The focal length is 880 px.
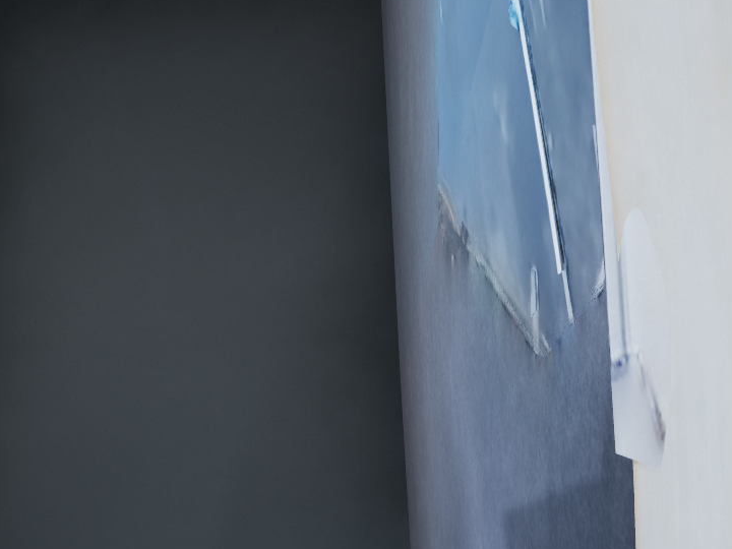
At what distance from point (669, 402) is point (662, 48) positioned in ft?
0.592

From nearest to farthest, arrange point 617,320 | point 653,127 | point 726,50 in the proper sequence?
1. point 726,50
2. point 653,127
3. point 617,320

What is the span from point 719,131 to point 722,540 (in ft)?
0.584

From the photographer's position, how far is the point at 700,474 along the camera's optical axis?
16.15 inches

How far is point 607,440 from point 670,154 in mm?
1573

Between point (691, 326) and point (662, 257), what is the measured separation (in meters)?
0.052

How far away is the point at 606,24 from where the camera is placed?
0.527 m

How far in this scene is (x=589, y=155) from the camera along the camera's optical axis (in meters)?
1.959

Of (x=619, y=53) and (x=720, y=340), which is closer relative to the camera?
(x=720, y=340)

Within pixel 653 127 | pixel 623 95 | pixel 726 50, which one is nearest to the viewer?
pixel 726 50

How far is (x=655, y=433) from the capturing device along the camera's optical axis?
47.8 centimetres

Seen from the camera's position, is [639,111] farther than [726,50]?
Yes

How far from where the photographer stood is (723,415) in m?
0.382

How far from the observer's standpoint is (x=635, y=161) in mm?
494

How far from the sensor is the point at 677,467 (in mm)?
444

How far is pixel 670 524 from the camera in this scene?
1.492 feet

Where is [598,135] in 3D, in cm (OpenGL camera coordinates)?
(15.0, 9.0, -56.9)

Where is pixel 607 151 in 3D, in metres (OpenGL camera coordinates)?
(0.148, 0.075, -0.539)

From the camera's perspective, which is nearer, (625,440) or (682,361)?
(682,361)

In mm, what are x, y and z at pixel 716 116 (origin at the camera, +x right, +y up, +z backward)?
(152, 69, -382)

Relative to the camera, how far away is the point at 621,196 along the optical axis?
522 millimetres

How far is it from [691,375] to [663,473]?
7.3 cm

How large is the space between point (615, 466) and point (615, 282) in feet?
4.676
